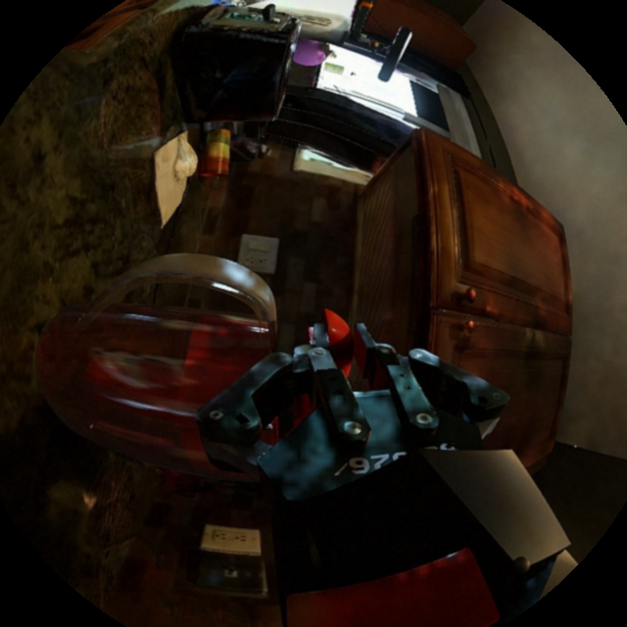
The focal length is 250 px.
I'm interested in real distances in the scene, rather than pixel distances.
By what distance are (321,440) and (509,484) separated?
5.7cm

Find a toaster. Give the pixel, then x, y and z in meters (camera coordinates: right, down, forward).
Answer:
[256,43], at (-0.085, -0.400, 0.210)

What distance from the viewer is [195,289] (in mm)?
689

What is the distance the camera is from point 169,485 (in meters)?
0.47

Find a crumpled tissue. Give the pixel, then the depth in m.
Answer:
[186, 155], 0.391 m

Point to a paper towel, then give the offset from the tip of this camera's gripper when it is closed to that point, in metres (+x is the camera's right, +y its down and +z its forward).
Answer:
(167, 188), offset (-0.297, -0.257, 0.212)

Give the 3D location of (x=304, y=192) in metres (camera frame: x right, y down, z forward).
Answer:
(-0.031, -0.408, 0.781)

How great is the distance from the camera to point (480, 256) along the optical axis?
1.435ft

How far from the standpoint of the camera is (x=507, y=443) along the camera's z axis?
1.469ft

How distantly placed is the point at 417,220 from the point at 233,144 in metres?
0.71

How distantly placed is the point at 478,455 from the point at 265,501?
2.178ft

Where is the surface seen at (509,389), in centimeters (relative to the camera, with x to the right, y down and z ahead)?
(46.3, 17.9, 44.8)

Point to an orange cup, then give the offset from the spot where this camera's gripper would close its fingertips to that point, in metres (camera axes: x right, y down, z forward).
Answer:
[213, 168], offset (-0.267, -0.378, 0.351)

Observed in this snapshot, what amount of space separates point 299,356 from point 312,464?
2.79 inches

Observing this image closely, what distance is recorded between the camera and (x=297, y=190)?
0.78 m

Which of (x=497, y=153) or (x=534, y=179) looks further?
(x=497, y=153)

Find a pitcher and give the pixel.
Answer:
(124,402)

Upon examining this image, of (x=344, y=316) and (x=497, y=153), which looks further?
(x=497, y=153)

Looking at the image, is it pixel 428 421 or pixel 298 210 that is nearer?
pixel 428 421

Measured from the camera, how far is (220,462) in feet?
0.26

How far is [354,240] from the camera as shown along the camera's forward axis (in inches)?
31.82

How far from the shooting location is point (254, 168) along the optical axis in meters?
0.75
